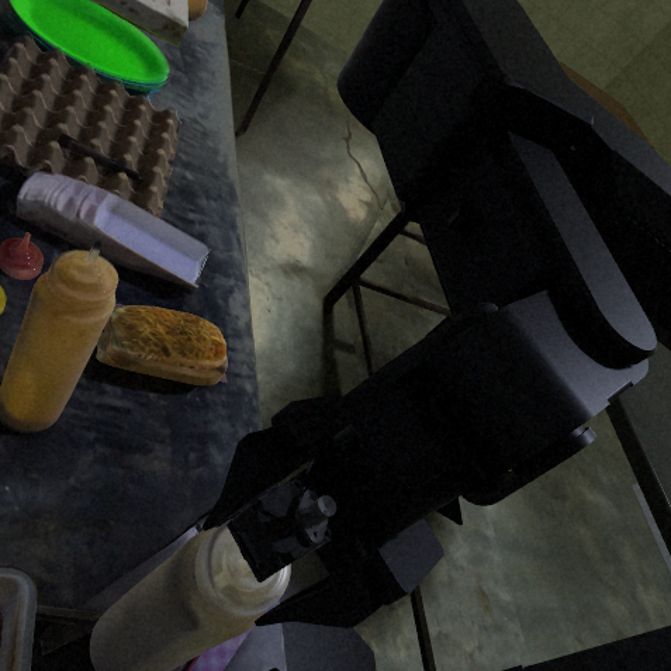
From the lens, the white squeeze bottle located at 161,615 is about 35.4 cm away.
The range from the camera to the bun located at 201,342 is 78.5 cm.
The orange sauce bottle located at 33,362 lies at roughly 55.7 cm from the camera.
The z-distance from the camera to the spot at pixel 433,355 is 27.0 cm.
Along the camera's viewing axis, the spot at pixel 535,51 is 39.7 cm out.
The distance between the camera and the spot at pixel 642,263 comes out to 44.8 cm.
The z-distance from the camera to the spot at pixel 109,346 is 72.6 cm.
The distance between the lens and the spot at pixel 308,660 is 129.4 cm.
